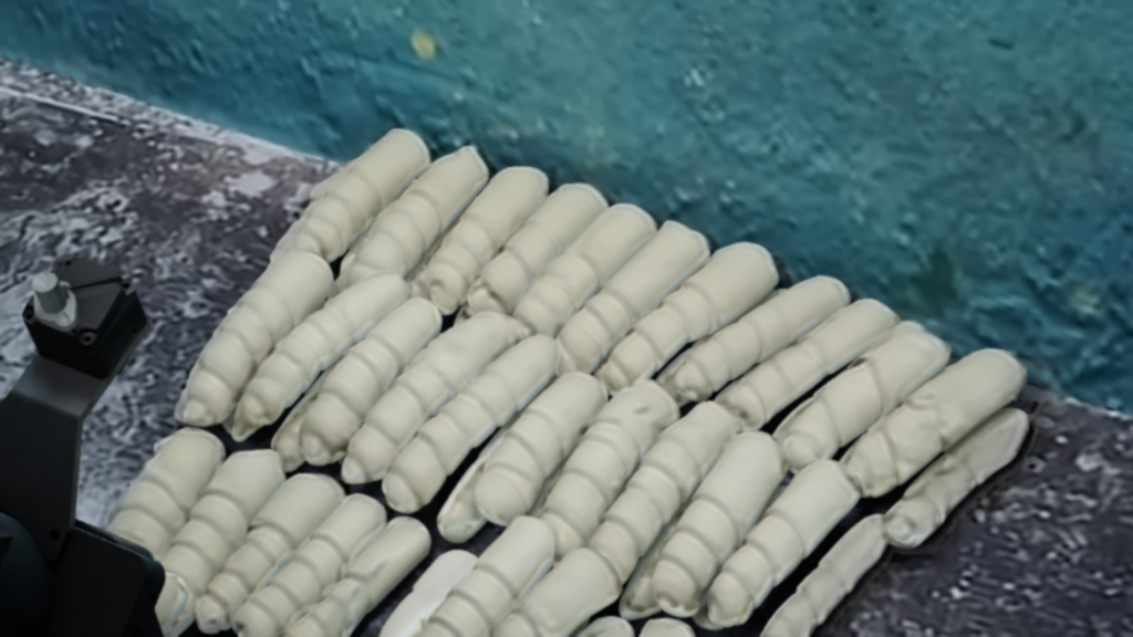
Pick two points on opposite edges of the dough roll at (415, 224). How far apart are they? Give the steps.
True size ≈ 2.3 cm
Edges: (391, 203), (434, 240)
Size in pixels = √((434 − 391)² + (240 − 203)²) = 57 px
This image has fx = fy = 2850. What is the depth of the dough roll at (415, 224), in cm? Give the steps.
Distance from the camera = focal length × true size ÷ size in pixels = 2850 × 2.3 ÷ 57 = 115.0 cm
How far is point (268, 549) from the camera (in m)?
1.04
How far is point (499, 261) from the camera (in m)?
1.13
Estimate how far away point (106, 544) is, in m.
0.83
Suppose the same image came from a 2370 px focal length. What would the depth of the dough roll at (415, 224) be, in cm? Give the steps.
Distance from the camera = focal length × true size ÷ size in pixels = 2370 × 2.3 ÷ 57 = 95.6 cm
